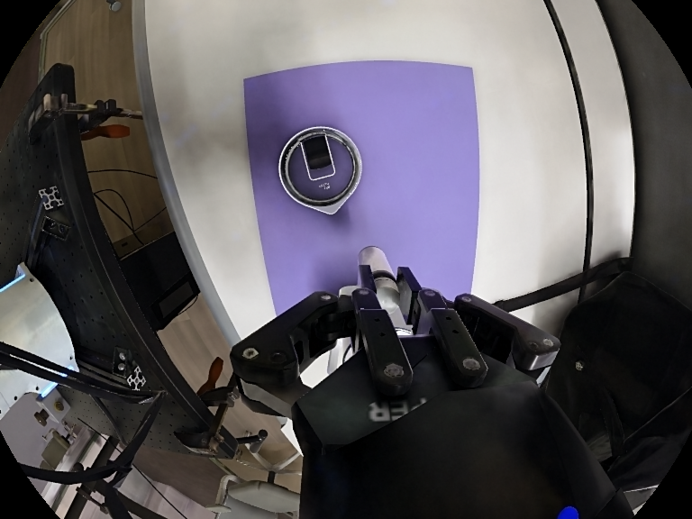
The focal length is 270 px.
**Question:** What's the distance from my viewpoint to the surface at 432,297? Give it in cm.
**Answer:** 12.3 centimetres

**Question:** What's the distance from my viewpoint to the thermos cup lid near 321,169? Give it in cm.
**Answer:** 26.7 centimetres

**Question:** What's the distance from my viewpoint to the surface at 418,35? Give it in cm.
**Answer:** 21.7 centimetres

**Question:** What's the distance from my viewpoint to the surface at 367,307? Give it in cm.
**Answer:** 11.2 centimetres

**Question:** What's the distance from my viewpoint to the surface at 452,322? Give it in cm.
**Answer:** 9.6 centimetres

